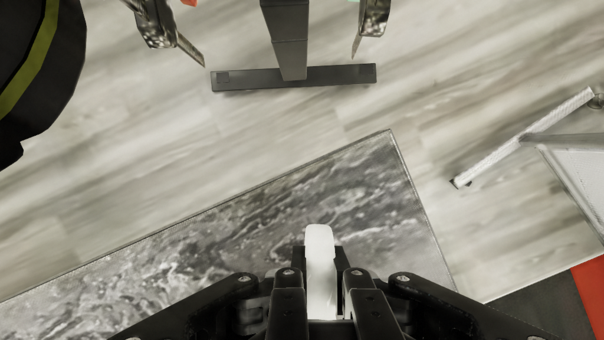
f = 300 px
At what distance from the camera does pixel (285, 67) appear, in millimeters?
Roughly 863 mm from the viewpoint.
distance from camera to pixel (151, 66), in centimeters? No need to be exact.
119 cm from the camera.
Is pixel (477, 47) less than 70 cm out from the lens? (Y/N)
N.
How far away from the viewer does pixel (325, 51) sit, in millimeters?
It's 1185 mm away.
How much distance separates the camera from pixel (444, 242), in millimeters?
Somewhere near 1251 mm.
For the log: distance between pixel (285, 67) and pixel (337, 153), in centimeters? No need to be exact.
approx 68 cm
